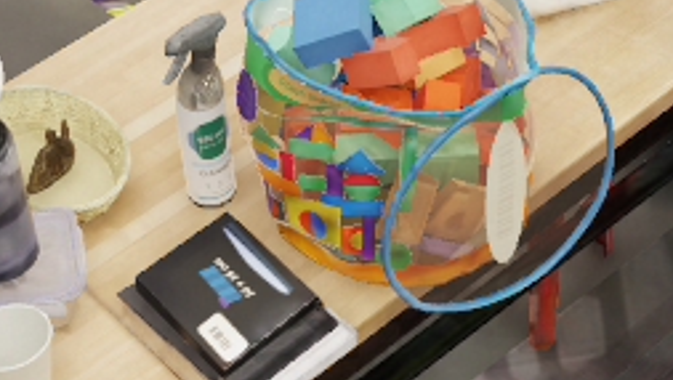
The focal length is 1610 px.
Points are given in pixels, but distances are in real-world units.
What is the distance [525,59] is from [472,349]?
1426 mm

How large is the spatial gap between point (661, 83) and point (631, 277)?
1165mm

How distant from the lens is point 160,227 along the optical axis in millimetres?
1844

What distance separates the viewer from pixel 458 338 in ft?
8.460

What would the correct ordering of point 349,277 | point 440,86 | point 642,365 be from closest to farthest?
point 440,86 < point 349,277 < point 642,365

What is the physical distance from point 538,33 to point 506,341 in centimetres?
105.8

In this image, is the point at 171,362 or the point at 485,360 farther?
the point at 485,360

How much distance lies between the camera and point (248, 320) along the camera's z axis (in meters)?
1.688

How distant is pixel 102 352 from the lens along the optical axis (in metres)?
1.722

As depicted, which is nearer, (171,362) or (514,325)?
(171,362)

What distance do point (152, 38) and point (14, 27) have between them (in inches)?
65.92

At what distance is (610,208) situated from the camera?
9.026ft

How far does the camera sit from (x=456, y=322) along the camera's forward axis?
2592 millimetres

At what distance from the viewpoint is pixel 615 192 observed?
2775mm

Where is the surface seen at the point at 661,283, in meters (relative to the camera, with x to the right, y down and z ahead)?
(0.607, 0.174, 3.085)

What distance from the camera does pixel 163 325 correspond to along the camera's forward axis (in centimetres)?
171.5

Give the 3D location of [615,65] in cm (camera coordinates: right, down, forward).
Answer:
(34.1, -15.3, 200.6)
